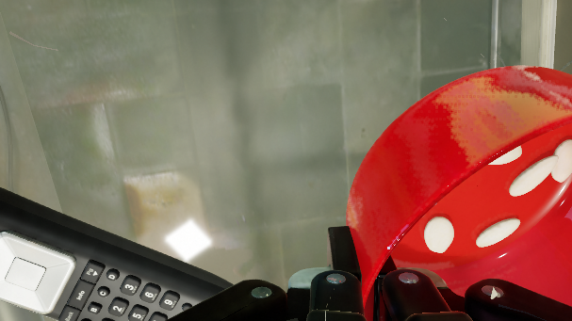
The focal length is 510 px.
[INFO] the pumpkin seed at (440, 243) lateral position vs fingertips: 4 cm to the right
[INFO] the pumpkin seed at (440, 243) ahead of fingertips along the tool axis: 3 cm
